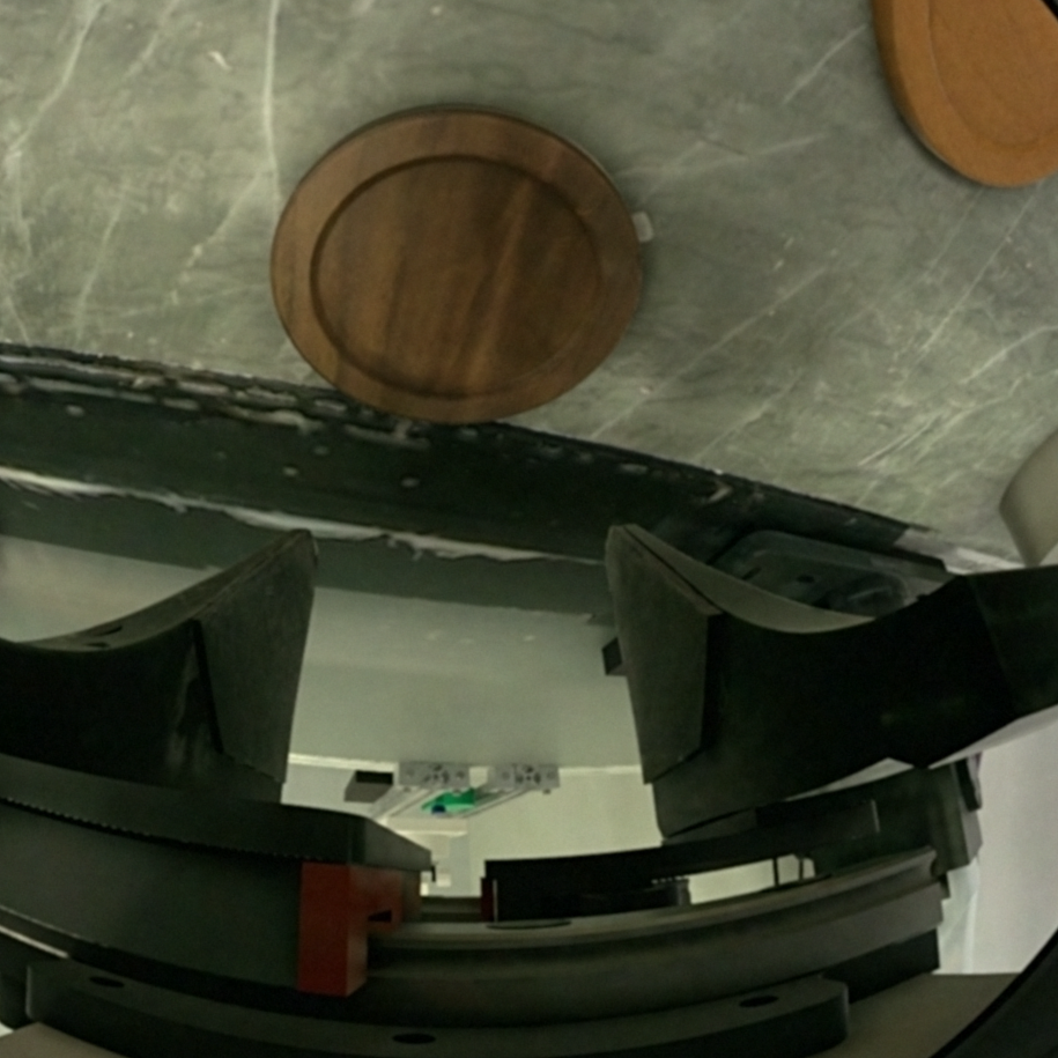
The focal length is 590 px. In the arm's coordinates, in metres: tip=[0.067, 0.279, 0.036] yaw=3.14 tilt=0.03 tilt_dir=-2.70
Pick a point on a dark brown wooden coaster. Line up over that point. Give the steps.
Dark brown wooden coaster: pixel (402, 271)
Spot straight below the gripper: (458, 411)
Gap right in the image ~ -0.011 m
Gap up in the image ~ 0.047 m
Image right, in the arm's axes = (cos(yaw), sin(yaw)) = (cos(3.14), sin(3.14)) = (-1.000, 0.002)
Image up, in the arm's axes = (-sin(yaw), cos(yaw)) = (-0.002, -1.000)
Move = gap right * image right + gap up * image up = -0.011 * (-1.000, 0.002) + 0.047 * (-0.002, -1.000) = (0.011, -0.047) m
Goal = tip + move = (0.067, 0.279) + (0.011, -0.047) = (0.078, 0.232) m
Length of the move = sqrt(0.011**2 + (-0.047)**2) = 0.048 m
Already lined up (within 0.02 m)? 0.048 >= 0.02, so no
